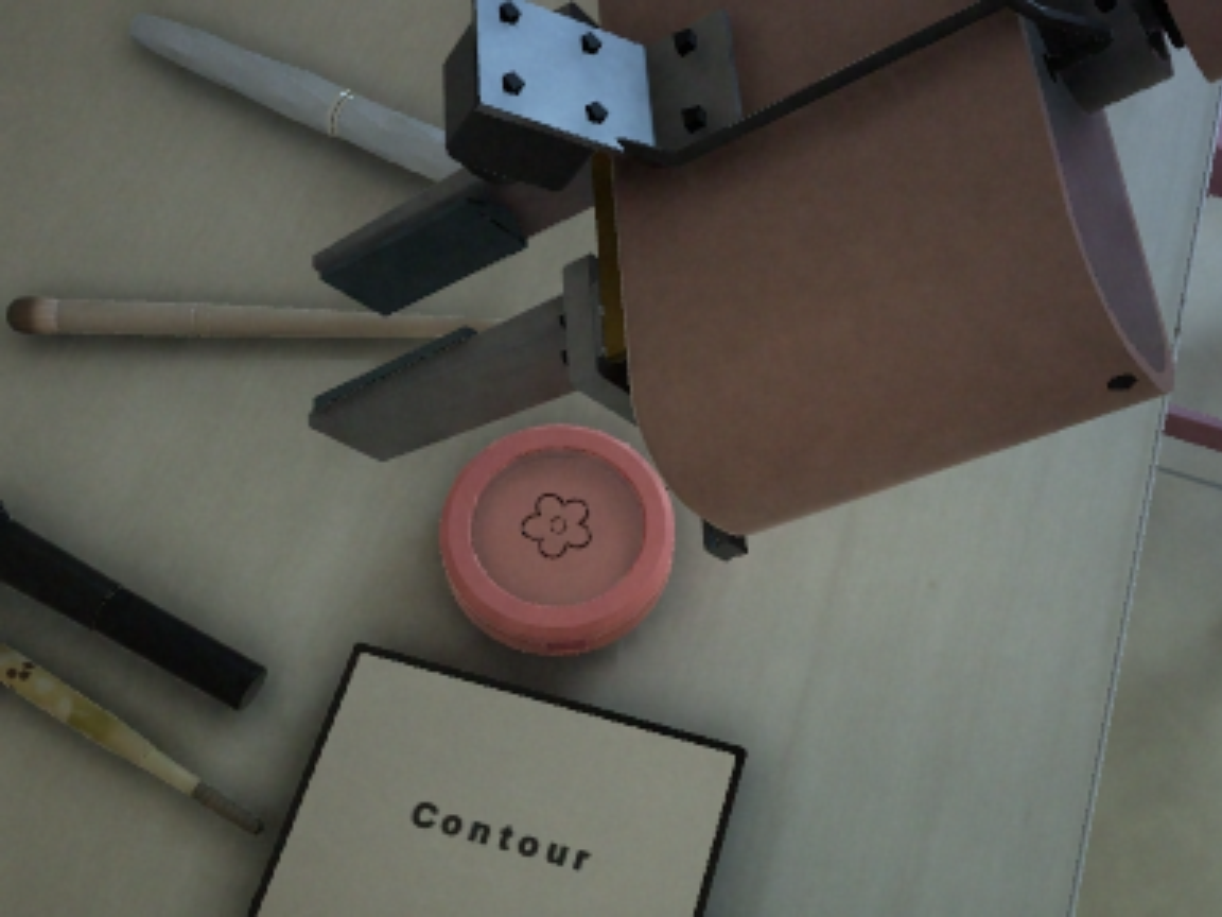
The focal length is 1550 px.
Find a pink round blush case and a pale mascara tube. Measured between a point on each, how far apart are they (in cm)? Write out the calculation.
Pink round blush case: pixel (558, 549), depth ~ 38.7 cm
Pale mascara tube: pixel (393, 135), depth ~ 43.7 cm
Difference in the image plane ~ 12.6 cm
Depth difference = 43.7 - 38.7 = 5.0 cm
Total distance = sqrt(difference in the image plane**2 + depth difference**2) = sqrt(12.6**2 + 5.0**2) = 13.6 cm
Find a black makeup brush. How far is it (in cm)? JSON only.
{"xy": [58, 590], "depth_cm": 36.7}
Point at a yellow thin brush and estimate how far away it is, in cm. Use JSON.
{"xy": [33, 679], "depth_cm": 36.7}
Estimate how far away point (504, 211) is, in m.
0.333
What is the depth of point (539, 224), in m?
0.340
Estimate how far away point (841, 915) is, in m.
0.375
